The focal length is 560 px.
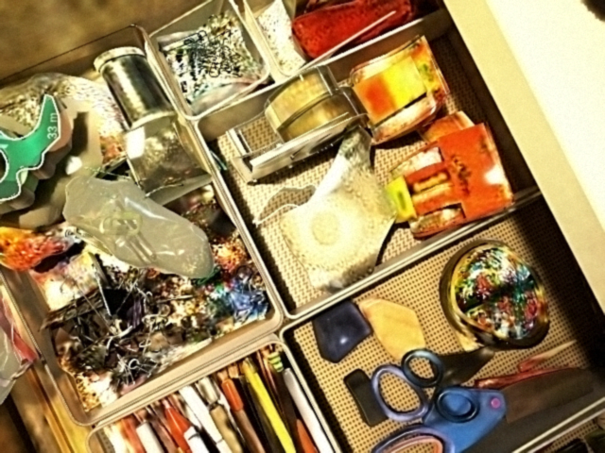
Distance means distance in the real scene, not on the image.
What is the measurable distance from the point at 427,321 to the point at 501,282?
6.5 cm

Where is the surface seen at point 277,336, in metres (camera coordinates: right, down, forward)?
(-0.019, 0.083, 0.423)

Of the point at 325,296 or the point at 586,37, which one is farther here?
the point at 325,296

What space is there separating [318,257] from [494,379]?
6.61 inches

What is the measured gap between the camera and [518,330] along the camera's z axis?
41.3 cm

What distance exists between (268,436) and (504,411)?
0.173m

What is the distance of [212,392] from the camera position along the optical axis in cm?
37.9

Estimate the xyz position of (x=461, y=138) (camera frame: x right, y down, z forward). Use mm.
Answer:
(102, -56, 361)

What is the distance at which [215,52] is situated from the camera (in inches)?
15.91

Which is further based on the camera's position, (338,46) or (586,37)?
(338,46)

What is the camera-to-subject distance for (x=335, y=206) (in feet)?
1.314

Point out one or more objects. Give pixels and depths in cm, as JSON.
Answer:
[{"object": "metallic spool", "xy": [143, 107], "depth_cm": 37.4}, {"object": "orange package", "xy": [429, 181], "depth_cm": 37.5}, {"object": "white pen", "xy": [323, 442], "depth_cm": 38.7}, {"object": "clear tape dispenser", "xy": [297, 133], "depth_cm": 37.8}]

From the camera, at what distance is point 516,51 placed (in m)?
0.251

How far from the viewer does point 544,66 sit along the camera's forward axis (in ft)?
0.824

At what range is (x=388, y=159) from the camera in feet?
1.466

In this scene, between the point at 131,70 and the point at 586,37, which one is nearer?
the point at 586,37

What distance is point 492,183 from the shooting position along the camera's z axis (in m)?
0.351

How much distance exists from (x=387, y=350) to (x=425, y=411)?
0.051 meters
